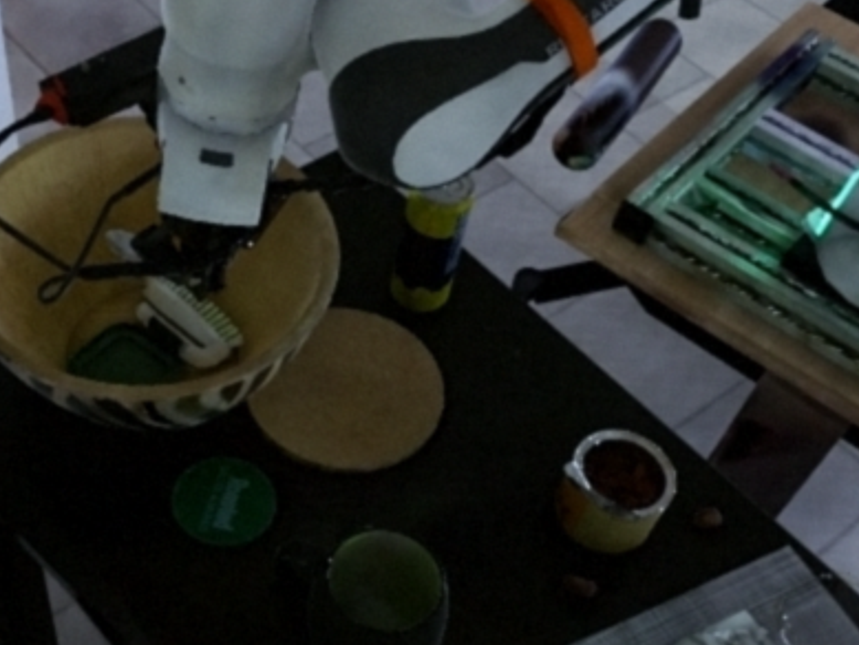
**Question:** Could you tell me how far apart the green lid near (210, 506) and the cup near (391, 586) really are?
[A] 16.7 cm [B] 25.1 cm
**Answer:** A

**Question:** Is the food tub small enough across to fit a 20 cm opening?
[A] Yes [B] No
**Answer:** A

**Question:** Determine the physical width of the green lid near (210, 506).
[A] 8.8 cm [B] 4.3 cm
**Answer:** A

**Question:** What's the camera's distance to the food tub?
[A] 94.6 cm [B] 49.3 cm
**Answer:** A

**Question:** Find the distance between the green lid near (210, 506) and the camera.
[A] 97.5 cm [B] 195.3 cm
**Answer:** A

